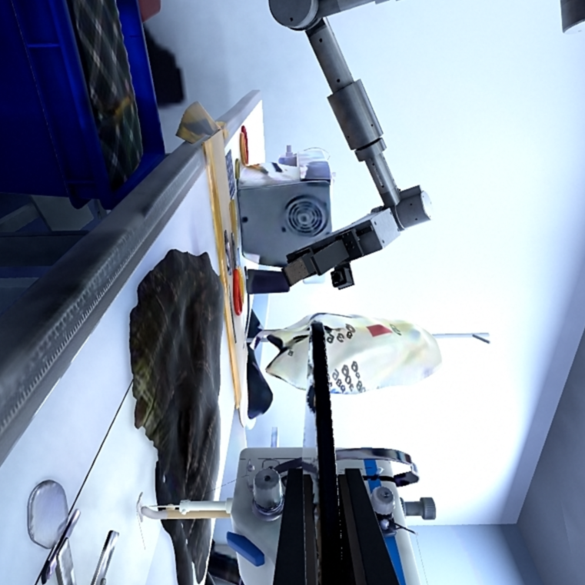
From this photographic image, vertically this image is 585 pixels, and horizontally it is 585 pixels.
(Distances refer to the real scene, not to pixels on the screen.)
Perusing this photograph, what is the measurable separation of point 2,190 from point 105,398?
2.297 feet

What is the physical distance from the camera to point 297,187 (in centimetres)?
100.1

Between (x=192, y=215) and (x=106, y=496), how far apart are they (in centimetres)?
38.9

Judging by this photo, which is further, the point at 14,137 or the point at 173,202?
the point at 14,137

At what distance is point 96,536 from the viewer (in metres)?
0.324

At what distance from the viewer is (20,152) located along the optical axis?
0.797m

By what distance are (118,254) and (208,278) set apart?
29.3 centimetres

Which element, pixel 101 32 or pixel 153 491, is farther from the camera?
pixel 101 32

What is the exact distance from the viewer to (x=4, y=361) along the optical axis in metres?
0.235

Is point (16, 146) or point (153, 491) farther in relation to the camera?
point (16, 146)

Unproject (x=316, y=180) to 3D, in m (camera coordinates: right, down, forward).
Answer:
(0.056, -0.264, 1.029)

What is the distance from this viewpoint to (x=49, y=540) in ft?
0.861

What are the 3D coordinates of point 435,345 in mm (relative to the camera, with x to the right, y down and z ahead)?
(337, 123, 1043)

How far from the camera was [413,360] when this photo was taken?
1.021 meters

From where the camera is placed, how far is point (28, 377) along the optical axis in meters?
0.246

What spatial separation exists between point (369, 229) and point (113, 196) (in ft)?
1.683

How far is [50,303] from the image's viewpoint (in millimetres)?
284
